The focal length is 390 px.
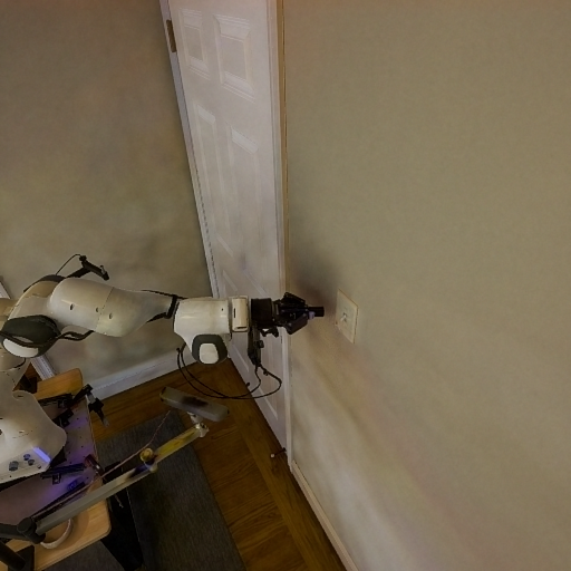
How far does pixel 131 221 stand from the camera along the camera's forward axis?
6.186 feet

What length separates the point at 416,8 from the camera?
1.748 ft

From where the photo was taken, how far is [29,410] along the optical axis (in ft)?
3.694

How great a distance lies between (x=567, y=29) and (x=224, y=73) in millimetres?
1018

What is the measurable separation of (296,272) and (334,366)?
0.298m

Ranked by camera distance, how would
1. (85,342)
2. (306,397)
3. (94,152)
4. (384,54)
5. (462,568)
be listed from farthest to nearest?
(85,342)
(94,152)
(306,397)
(462,568)
(384,54)

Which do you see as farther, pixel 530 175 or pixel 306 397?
pixel 306 397

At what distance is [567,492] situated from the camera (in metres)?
0.568

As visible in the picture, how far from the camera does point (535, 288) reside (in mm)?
509

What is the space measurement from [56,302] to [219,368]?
179.8cm

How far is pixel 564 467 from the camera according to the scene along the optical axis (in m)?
0.558

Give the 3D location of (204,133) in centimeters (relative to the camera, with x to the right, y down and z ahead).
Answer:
(-31.7, -59.8, 154.3)

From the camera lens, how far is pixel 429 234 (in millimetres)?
645

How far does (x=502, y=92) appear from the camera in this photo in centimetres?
46.7

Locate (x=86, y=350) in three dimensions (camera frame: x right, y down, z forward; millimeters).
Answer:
(-1092, 358, 2157)

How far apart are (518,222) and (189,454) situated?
204.8 centimetres

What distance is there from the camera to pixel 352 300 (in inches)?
36.75

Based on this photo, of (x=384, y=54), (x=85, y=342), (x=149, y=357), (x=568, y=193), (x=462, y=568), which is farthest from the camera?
(x=149, y=357)

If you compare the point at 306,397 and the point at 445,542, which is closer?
the point at 445,542

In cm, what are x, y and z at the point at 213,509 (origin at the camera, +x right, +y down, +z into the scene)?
(-34.5, 107.2, 188.6)

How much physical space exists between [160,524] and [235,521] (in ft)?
1.160

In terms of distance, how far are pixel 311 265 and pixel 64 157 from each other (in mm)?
1208

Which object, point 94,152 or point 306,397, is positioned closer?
point 306,397
